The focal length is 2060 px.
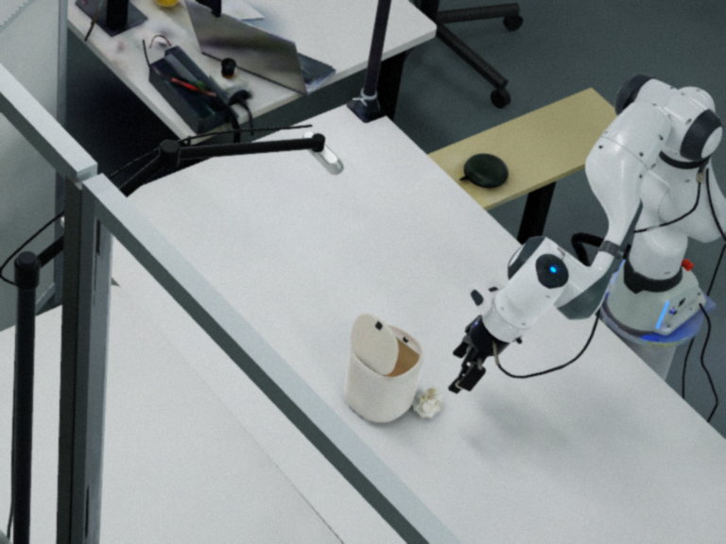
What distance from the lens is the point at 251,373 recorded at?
2353 mm

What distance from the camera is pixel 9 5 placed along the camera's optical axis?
13.785ft

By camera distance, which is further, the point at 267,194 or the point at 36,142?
the point at 267,194

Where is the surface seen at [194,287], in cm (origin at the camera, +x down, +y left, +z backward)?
(1.8, 19.7, -240.6)

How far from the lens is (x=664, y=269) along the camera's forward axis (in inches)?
169.74

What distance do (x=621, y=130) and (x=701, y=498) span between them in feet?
2.394

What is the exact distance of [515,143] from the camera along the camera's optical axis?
4709 millimetres

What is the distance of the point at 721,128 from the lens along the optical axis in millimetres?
3900

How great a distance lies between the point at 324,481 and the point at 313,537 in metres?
0.134

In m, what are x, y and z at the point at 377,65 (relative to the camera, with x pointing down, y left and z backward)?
(-0.454, -0.032, -4.526)

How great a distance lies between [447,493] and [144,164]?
1944 millimetres

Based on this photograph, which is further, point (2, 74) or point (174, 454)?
point (174, 454)

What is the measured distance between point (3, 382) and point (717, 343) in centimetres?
212.5

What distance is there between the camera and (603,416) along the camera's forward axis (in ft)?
13.342

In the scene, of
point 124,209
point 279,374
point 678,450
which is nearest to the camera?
point 279,374

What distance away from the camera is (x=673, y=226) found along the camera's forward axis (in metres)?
4.216

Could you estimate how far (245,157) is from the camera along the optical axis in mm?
4469

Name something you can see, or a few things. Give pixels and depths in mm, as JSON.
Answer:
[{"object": "laptop", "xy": [224, 34], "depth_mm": 4633}, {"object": "dark round disc", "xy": [480, 168], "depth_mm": 4588}, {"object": "cream bin", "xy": [396, 359], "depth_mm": 3838}, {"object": "power supply", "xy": [196, 97], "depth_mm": 4565}]
